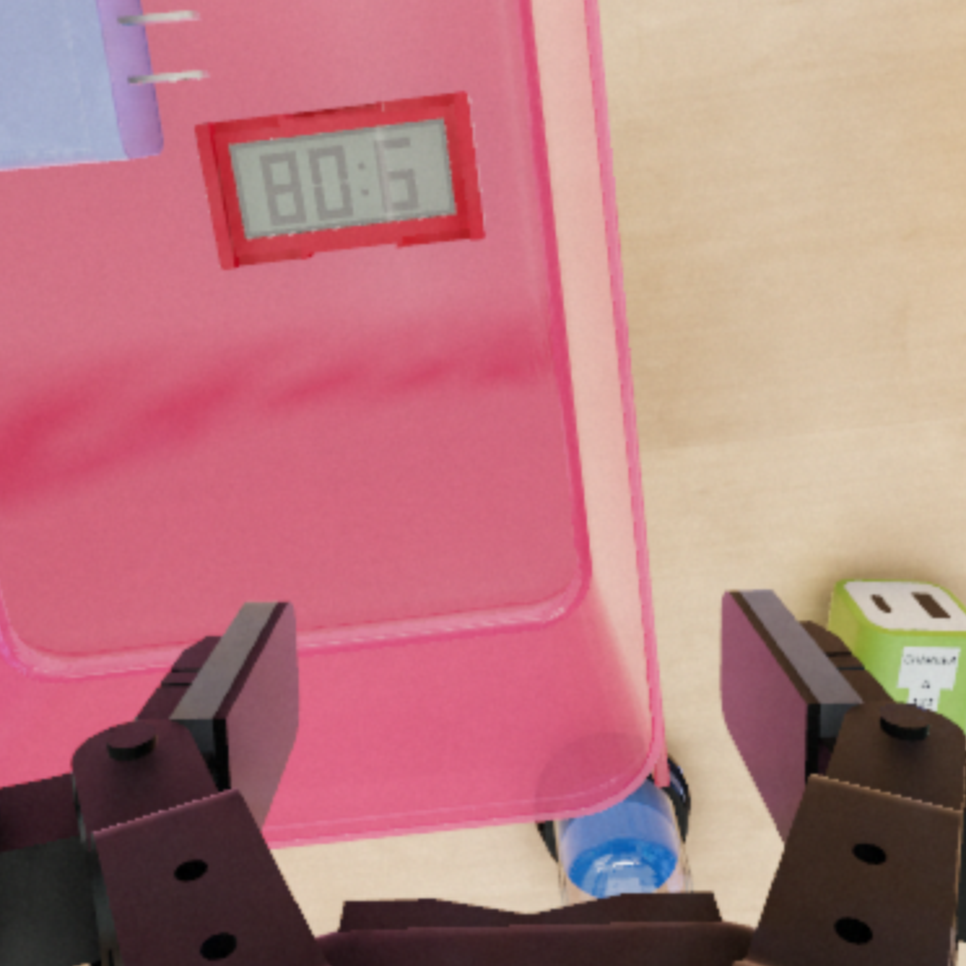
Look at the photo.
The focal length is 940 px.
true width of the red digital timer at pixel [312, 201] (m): 0.032
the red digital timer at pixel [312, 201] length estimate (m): 0.062
